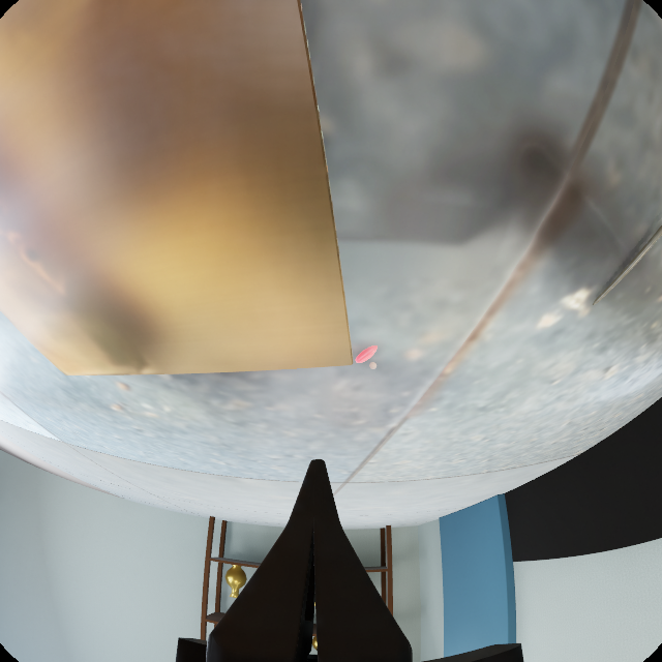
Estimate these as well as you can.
> Estimate, in the real 3D scene, the distance from the point at x=265, y=648 to the point at x=137, y=228.
1) 1.9in 2) 2.7in 3) 4.0in 4) 5.7in
3
> Can you estimate how far the point at x=40, y=136 is from the point at x=455, y=601?
1) 132.9in 2) 78.5in
2
> Which is farther out, the point at x=137, y=228 or the point at x=265, y=648?
1) the point at x=137, y=228 2) the point at x=265, y=648
1
> Determine the distance from the point at x=83, y=79 to the point at x=25, y=211.
1) 1.3in 2) 2.7in 3) 1.8in
3
> Could you estimate how far the point at x=83, y=79 is from the camera?
1) 0.8in 2) 2.3in 3) 1.3in
3
